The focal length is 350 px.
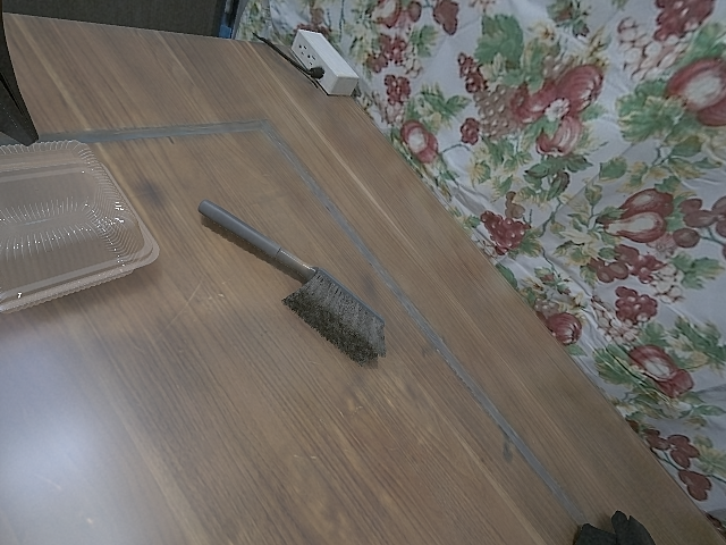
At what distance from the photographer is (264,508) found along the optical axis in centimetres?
31.2

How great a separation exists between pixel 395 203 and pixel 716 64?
0.446 m

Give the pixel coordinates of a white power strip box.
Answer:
(304, 48)

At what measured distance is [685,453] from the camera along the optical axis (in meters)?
0.632

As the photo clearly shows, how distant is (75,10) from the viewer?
145.7 cm

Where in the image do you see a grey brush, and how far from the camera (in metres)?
(344, 316), 0.421 metres

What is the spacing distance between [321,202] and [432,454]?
38.1cm

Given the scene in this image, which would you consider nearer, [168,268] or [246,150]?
[168,268]

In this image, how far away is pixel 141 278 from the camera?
36.1cm

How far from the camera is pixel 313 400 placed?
1.260ft

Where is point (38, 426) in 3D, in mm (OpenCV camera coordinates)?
(-246, 116, 269)

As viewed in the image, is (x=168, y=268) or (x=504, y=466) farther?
(x=504, y=466)

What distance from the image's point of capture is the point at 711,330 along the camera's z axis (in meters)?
0.527

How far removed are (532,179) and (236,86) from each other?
525 millimetres

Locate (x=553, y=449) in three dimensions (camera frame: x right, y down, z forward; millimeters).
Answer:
(281, 261, 523)

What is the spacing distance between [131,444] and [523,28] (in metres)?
0.732

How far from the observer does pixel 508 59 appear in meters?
0.583

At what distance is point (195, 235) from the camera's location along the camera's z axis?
41.7 centimetres

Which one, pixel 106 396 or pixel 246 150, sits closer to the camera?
pixel 106 396
